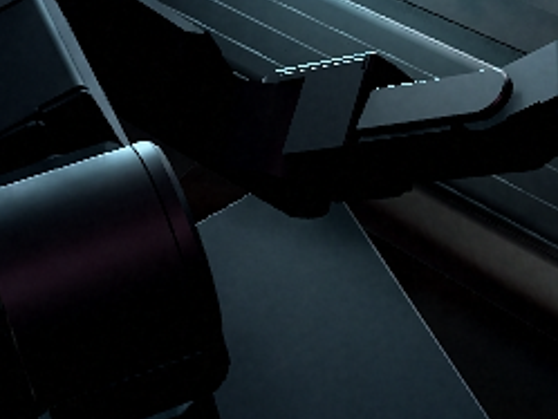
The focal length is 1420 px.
Quick one: depth of pixel 355,153?

Approx. 1.2 m.

Can you measure pixel 382,413 to pixel 272,415?

Approx. 0.1 m.

How far from the camera would you say pixel 348,373 is?

Approx. 1.3 m.

